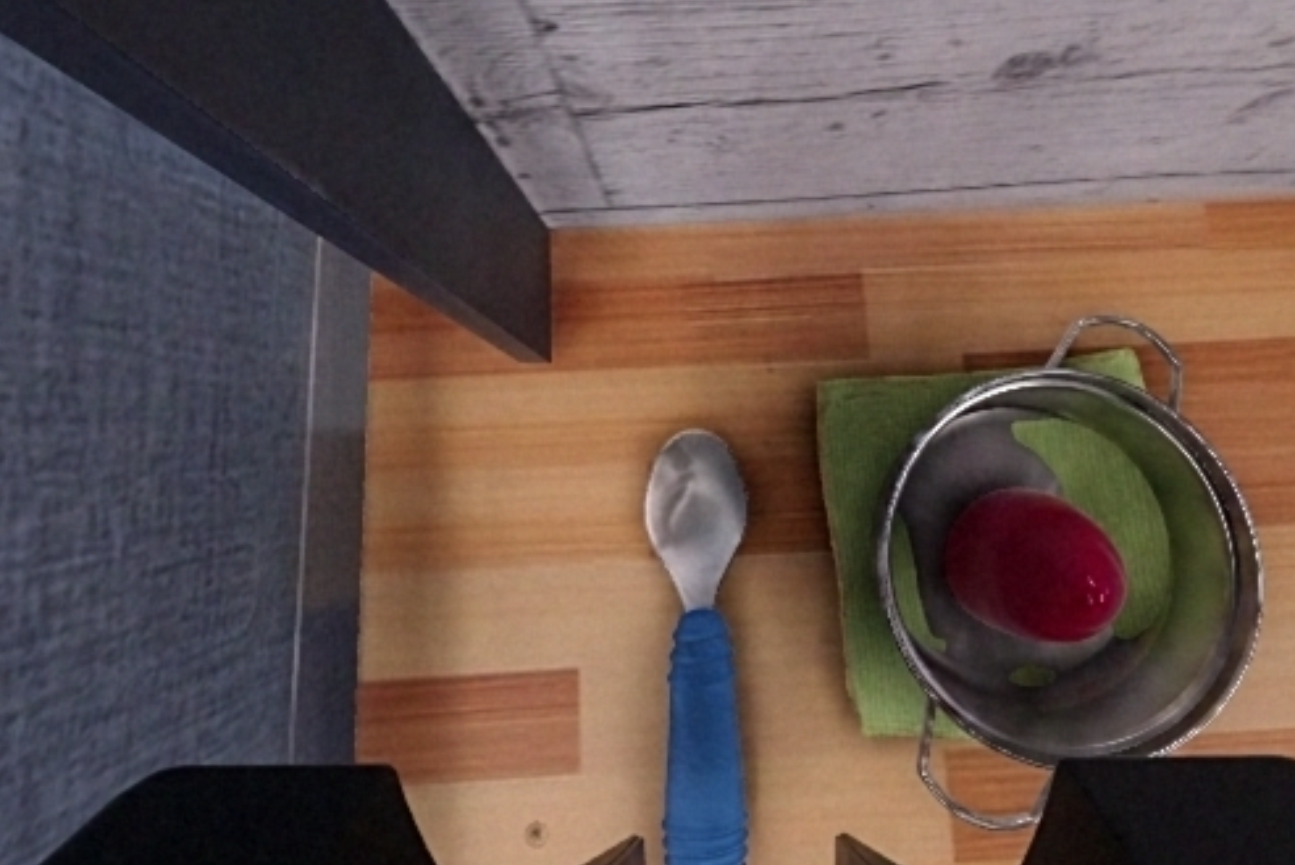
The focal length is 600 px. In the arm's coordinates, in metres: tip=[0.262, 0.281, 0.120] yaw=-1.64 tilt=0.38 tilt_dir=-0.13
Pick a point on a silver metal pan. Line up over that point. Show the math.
Silver metal pan: at (1154, 669)
Spot straight below the gripper: (737, 780)
Error right in the image ≈ 0.116 m
Error up in the image ≈ 0.027 m
Image right, in the arm's axes = (cos(yaw), sin(yaw)) = (cos(-1.64), sin(-1.64)) = (-0.069, -0.998)
Image up, in the arm's axes = (-sin(yaw), cos(yaw)) = (0.998, -0.069)
Move = error right · image right + error up · image up = 0.116 · (-0.069, -0.998) + 0.027 · (0.998, -0.069) = (0.019, -0.118) m
New position = tip + move = (0.262, 0.281) + (0.019, -0.118) = (0.281, 0.163) m
Distance to move = √(0.019² + (-0.118)²) = 0.120 m
Lined up before the move (within 0.02 m)? 0.120 ≥ 0.02, so no
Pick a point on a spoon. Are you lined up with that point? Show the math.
Spoon: at (702, 474)
Spot straight below the gripper: (737, 780)
Error right in the image ≈ -0.009 m
Error up in the image ≈ 0.083 m
Image right, in the arm's axes = (cos(yaw), sin(yaw)) = (cos(-1.64), sin(-1.64)) = (-0.069, -0.998)
Image up, in the arm's axes = (-sin(yaw), cos(yaw)) = (0.998, -0.069)
Move = error right · image right + error up · image up = -0.009 · (-0.069, -0.998) + 0.083 · (0.998, -0.069) = (0.083, 0.003) m
New position = tip + move = (0.262, 0.281) + (0.083, 0.003) = (0.345, 0.284) m
Distance to move = √(0.083² + 0.003²) = 0.083 m
Lined up (within 0.02 m)? 0.083 ≥ 0.02, so no
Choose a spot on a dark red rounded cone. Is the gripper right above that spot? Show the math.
Dark red rounded cone: at (1046, 550)
Spot straight below the gripper: (737, 780)
Error right in the image ≈ 0.076 m
Error up in the image ≈ 0.063 m
Image right, in the arm's axes = (cos(yaw), sin(yaw)) = (cos(-1.64), sin(-1.64)) = (-0.069, -0.998)
Image up, in the arm's axes = (-sin(yaw), cos(yaw)) = (0.998, -0.069)
Move = error right · image right + error up · image up = 0.076 · (-0.069, -0.998) + 0.063 · (0.998, -0.069) = (0.058, -0.080) m
New position = tip + move = (0.262, 0.281) + (0.058, -0.080) = (0.320, 0.201) m
Distance to move = √(0.058² + (-0.080)²) = 0.099 m
Lined up (within 0.02 m)? 0.099 ≥ 0.02, so no
